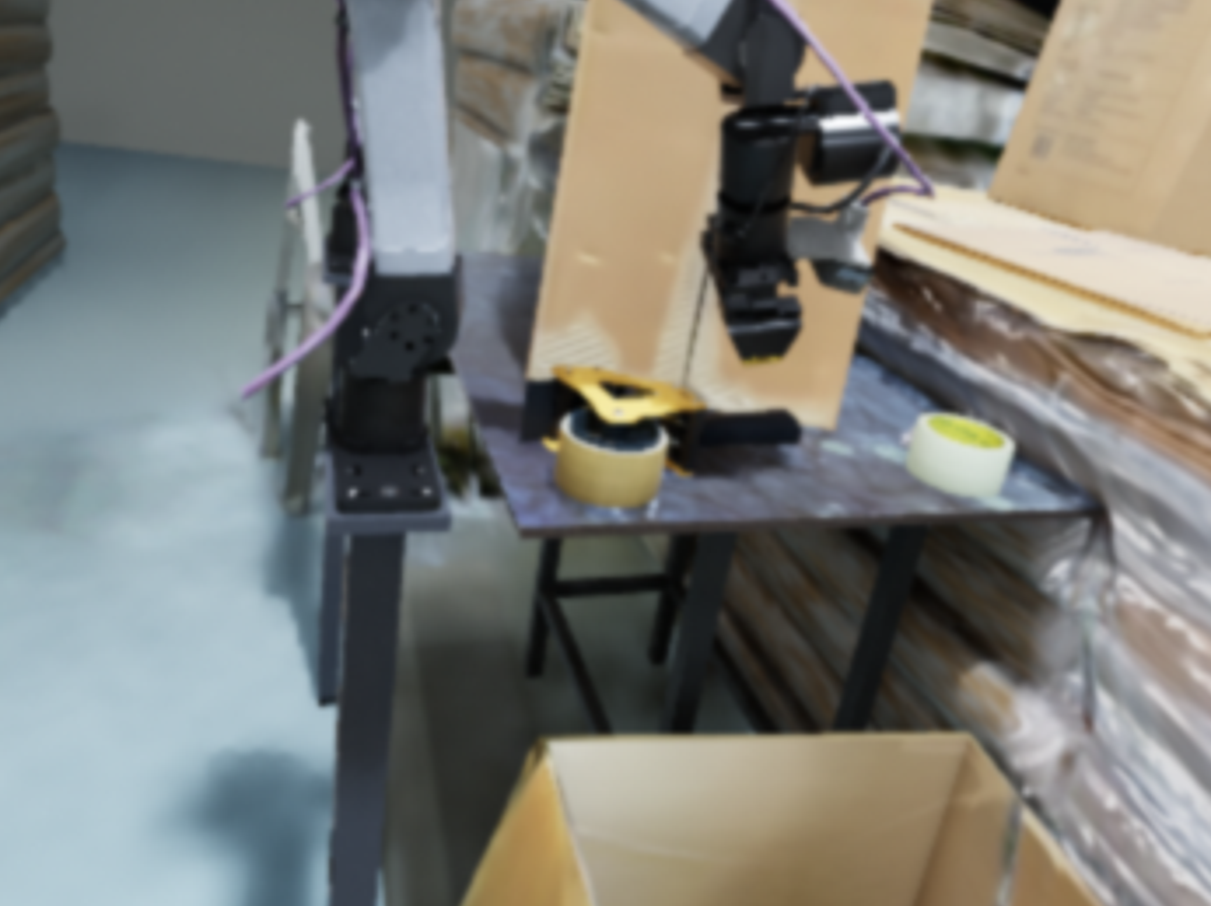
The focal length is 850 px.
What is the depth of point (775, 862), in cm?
87.2
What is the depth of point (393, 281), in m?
0.579
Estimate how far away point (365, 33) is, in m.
0.532
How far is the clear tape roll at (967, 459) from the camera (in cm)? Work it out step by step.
Actual size ≈ 11.1 cm
Opposite edges: (903, 437), (1007, 472)
Size in pixels = √((1007 - 903)² + (472 - 437)²) = 110 px
Distance from the camera = focal length × actual size / size in pixels = 850 × 11.1 / 110 = 85.8 cm
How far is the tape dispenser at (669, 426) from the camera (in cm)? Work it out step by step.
Actual size ≈ 23.7 cm
Opposite edges: (525, 399), (779, 447)
Size in pixels = √((779 - 525)² + (447 - 399)²) = 258 px
Distance from the camera = focal length × actual size / size in pixels = 850 × 23.7 / 258 = 78.1 cm
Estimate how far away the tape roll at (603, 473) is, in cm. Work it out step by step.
Actual size ≈ 8.2 cm
Opposite edges: (556, 457), (660, 473)
Size in pixels = √((660 - 556)² + (473 - 457)²) = 105 px
Distance from the camera = focal length × actual size / size in pixels = 850 × 8.2 / 105 = 66.4 cm
